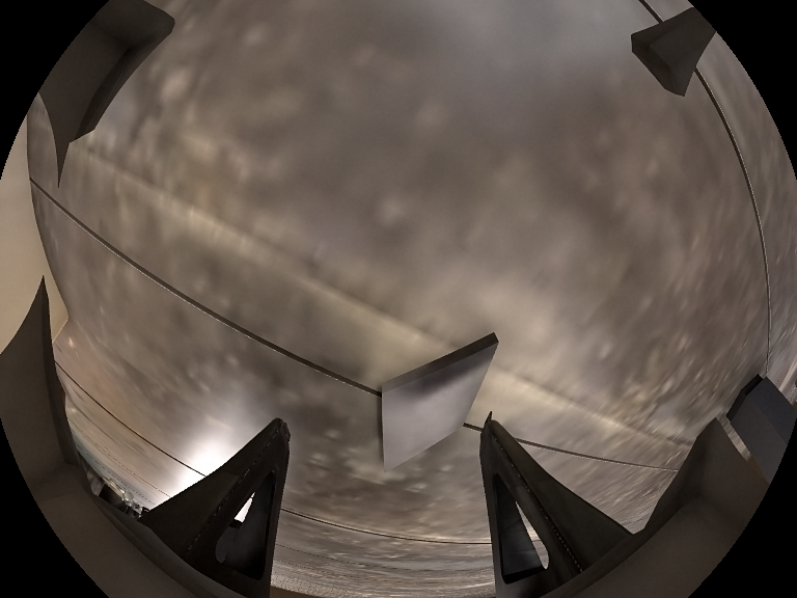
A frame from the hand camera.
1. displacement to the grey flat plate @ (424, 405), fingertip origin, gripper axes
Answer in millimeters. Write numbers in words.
right by fifteen millimetres, up by seven millimetres, forward by eight millimetres
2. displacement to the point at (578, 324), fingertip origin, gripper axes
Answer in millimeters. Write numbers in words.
right by seventy-two millimetres, up by thirty-eight millimetres, forward by fourteen millimetres
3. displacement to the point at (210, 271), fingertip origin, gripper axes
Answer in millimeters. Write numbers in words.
left by sixty millimetres, up by fifty-eight millimetres, forward by sixteen millimetres
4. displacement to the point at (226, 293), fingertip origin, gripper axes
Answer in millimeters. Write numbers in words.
left by fifty-five millimetres, up by fifty millimetres, forward by sixteen millimetres
